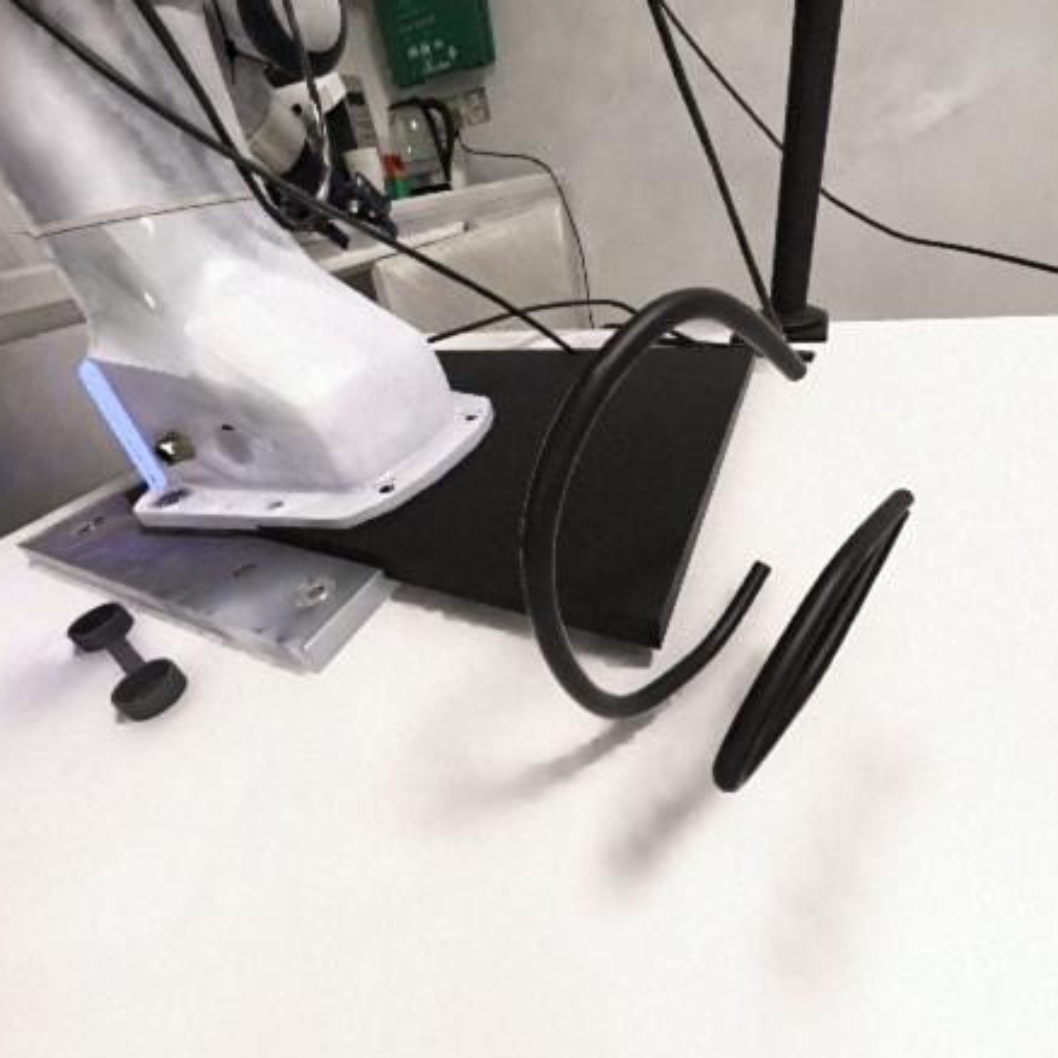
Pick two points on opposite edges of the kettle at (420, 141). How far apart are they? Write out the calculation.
True size ≈ 19.0 cm
Endpoints: (389, 145), (453, 138)
Size in the image = √((453 − 389)² + (145 − 138)²) = 64 px
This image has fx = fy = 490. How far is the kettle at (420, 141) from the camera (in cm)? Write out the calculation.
Distance from the camera = focal length × true size / size in the image = 490 × 19.0 / 64 = 145.5 cm
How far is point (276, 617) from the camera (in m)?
0.204
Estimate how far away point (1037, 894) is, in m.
0.110
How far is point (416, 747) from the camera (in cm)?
16.3
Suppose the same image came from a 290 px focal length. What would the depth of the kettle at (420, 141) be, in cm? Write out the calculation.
Distance from the camera = focal length × true size / size in the image = 290 × 19.0 / 64 = 86.1 cm
